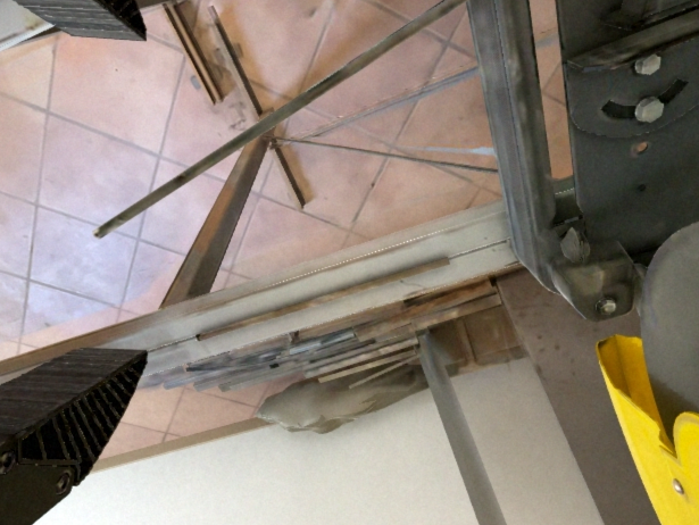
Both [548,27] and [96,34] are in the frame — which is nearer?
[96,34]

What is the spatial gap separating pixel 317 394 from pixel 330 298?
1.363 metres

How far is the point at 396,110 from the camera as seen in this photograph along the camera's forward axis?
1.311m

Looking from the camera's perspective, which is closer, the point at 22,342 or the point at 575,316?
the point at 575,316

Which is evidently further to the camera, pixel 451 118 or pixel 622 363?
pixel 451 118

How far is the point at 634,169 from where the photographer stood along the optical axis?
0.353m

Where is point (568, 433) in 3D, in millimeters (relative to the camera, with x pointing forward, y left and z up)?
(1203, -567, -442)

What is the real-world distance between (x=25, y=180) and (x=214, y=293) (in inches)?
48.59

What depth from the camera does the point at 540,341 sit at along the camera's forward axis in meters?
1.398

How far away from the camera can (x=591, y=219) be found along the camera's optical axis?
0.376 metres

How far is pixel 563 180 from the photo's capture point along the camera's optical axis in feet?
1.462

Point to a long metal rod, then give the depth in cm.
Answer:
(244, 138), 32.7 cm

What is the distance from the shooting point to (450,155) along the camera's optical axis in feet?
4.546

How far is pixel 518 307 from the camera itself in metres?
1.501

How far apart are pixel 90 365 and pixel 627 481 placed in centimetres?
128.7

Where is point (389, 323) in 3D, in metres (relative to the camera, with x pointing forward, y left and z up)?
(1.628, -0.139, -0.212)

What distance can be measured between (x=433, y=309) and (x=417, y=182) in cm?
44.9

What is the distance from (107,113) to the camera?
129.5cm
